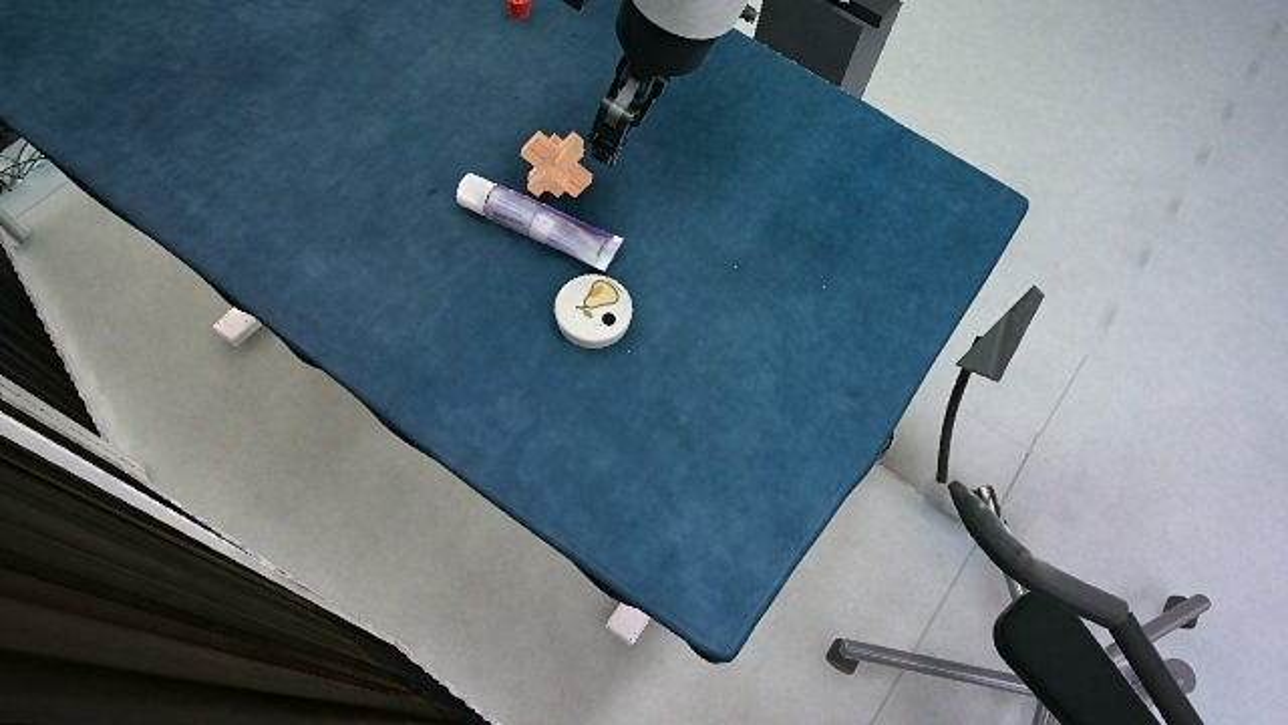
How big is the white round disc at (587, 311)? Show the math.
Physical size ≈ 7.0 cm
Endpoints: (555, 311), (631, 311)
Size in pixels = 631 − 555 = 76 px
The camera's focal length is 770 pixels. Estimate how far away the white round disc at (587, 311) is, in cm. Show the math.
Distance from the camera = focal length × physical size ÷ size in pixels = 770 × 7.0 ÷ 76 = 70.9 cm
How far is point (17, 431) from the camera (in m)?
0.399
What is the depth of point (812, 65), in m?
1.030
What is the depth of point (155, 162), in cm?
77.3
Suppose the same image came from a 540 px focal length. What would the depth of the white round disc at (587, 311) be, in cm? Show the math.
Distance from the camera = focal length × physical size ÷ size in pixels = 540 × 7.0 ÷ 76 = 49.7 cm
